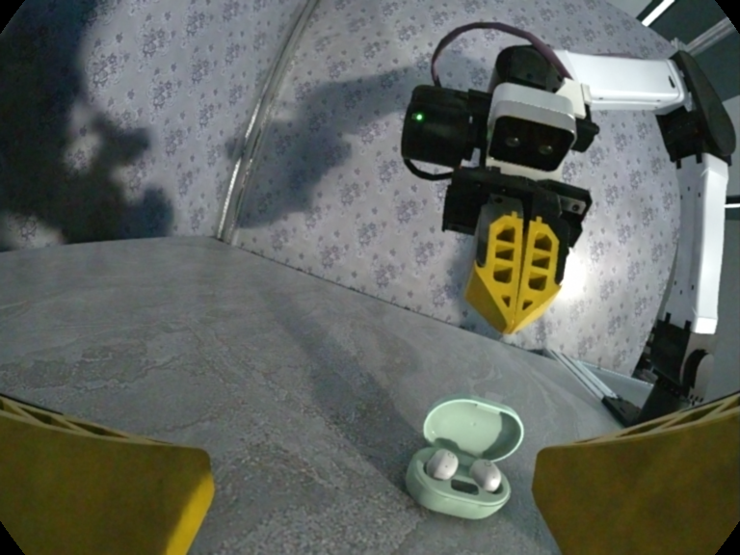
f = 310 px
What's nearer the camera in this picture, the spot at pixel (343, 504) or the light green charging case at (473, 434)?
Looks like the spot at pixel (343, 504).
What's nearer the camera in this picture, the spot at pixel (84, 186) or the white earbud at (443, 470)?
Looks like the white earbud at (443, 470).
What's nearer the camera in this picture, the spot at pixel (666, 395) or the spot at pixel (550, 187)?
Looks like the spot at pixel (550, 187).
What's nearer the camera in this picture, the spot at pixel (248, 58) or the spot at pixel (572, 337)?
Looks like the spot at pixel (248, 58).
Estimate the camera's range to the spot at pixel (278, 15).
18.2 inches or so.
Give me the direct distance from the light green charging case at (473, 434) to the white earbud at (443, 470).
Estimated: 1.6 inches.
Roughly how far is the spot at pixel (84, 186) from the spot at pixel (278, 15) in the actual scene?
Somewhere around 20.3 inches.
